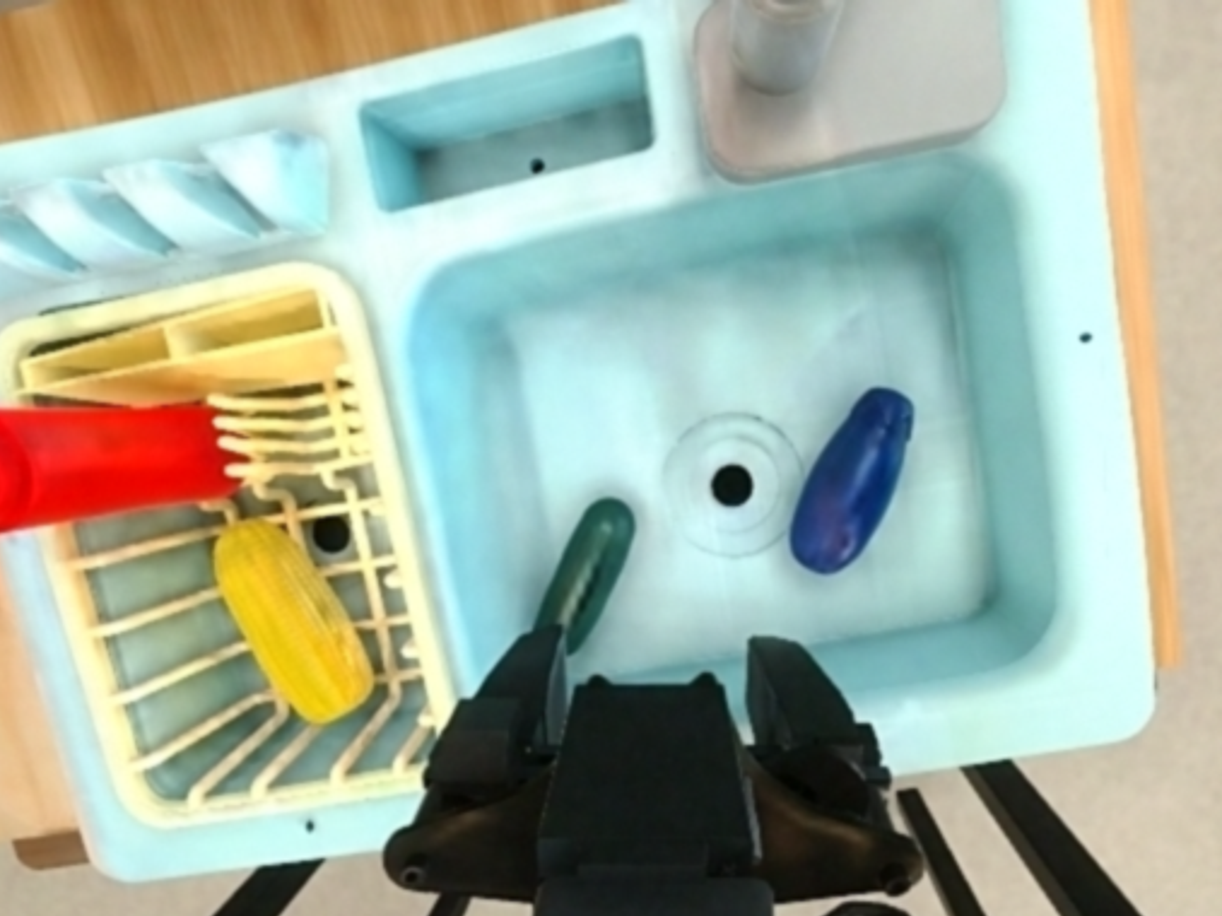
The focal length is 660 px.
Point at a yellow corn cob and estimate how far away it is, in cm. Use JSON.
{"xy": [324, 676], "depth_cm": 25.4}
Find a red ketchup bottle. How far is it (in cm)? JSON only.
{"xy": [112, 456], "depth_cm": 20.2}
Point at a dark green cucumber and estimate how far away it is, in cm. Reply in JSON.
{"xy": [586, 584], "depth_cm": 25.8}
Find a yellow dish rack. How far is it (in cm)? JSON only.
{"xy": [290, 314], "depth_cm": 23.3}
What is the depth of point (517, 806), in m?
0.124
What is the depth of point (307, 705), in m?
0.253
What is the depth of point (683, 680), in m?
0.271
